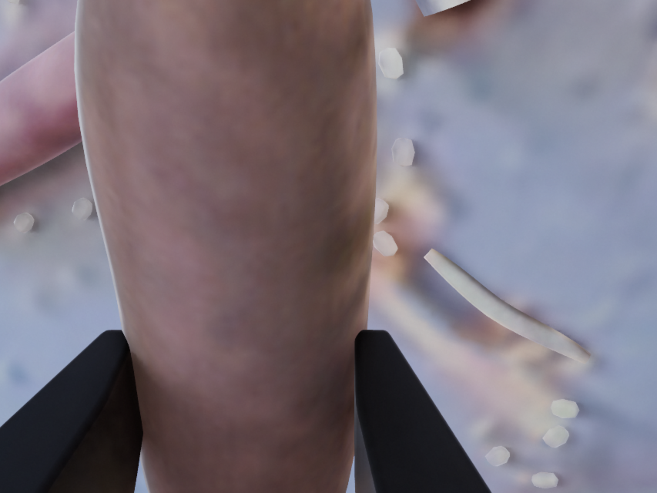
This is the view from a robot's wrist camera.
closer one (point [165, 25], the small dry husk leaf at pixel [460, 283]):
point [165, 25]
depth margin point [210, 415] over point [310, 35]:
1 inch
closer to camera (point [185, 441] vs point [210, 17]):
point [210, 17]
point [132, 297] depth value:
4 inches
